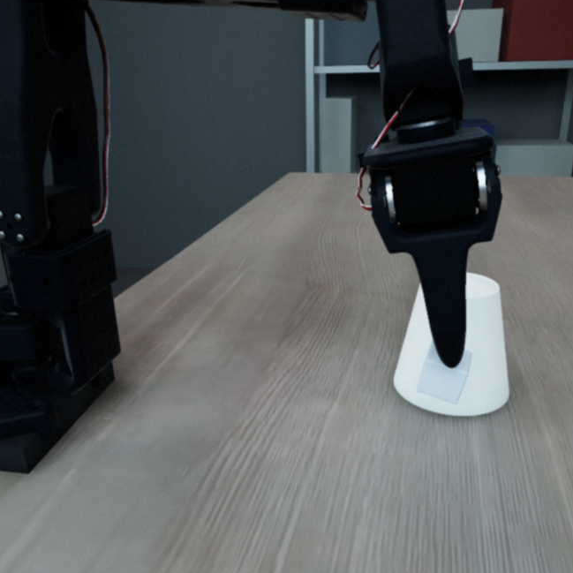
Input: From where this photo was taken, how far away is the surface at 459,116, in centimetres? Roughly is fine.
Output: The camera depth at the surface at 459,116 is 24 cm.
Input: From where this photo was taken, how far away is the surface at 101,418, in centimetres? Roughly is fine.
Output: The camera depth at the surface at 101,418 is 34 cm.
Input: From where this photo was taken, how far away is the surface at 520,394, in centimetres? Roughly is fine.
Output: The camera depth at the surface at 520,394 is 36 cm.
Input: From where this photo was taken, how far away is the surface at 431,148, in centimetres? Roughly is fine.
Output: The camera depth at the surface at 431,148 is 21 cm.
Input: From where this photo was taken, how far away is the surface at 380,534, in centimetres? Roughly is fine.
Output: The camera depth at the surface at 380,534 is 25 cm.
Input: From where this photo was taken, how far away is the surface at 65,505, in centimetres? Roughly is fine.
Output: The camera depth at the surface at 65,505 is 27 cm.
Input: The surface at 520,394 to the surface at 101,498, how far, in centimetres? Roughly is fine.
Output: The Euclidean distance from the surface at 520,394 to the surface at 101,498 measures 26 cm.
Input: So how far away from us is the surface at 101,498 in this picture, in centimetres? Roughly is fine.
Output: The estimated depth of the surface at 101,498 from the camera is 28 cm.
